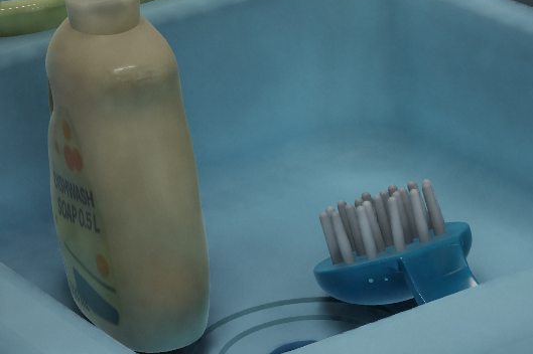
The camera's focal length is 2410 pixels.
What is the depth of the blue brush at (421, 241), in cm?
59.0
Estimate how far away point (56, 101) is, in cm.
58.3
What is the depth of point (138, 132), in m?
0.569
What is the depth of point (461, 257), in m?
0.582
